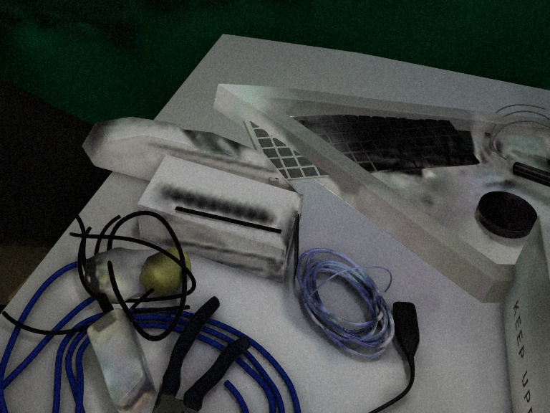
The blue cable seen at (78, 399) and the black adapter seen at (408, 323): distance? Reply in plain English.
Somewhere around 33.4 cm.
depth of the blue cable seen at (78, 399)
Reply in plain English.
The camera is 64.7 cm from the blue cable seen at (78, 399).
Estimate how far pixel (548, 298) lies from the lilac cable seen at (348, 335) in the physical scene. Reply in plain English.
Somewhere around 19.4 cm.
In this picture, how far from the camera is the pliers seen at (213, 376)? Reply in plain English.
It's roughly 67.2 cm from the lens.
